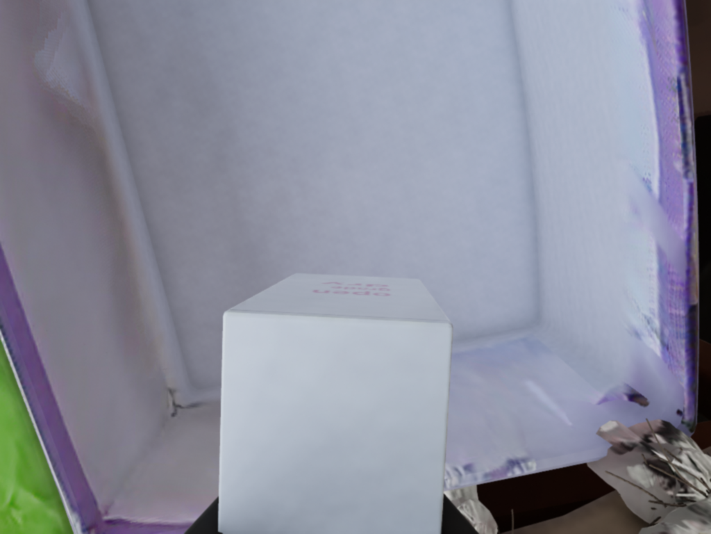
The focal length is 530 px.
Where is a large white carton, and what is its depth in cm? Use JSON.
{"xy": [339, 401], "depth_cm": 7.6}
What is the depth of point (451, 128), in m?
0.320
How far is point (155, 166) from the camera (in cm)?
31.9
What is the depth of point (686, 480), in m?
0.167
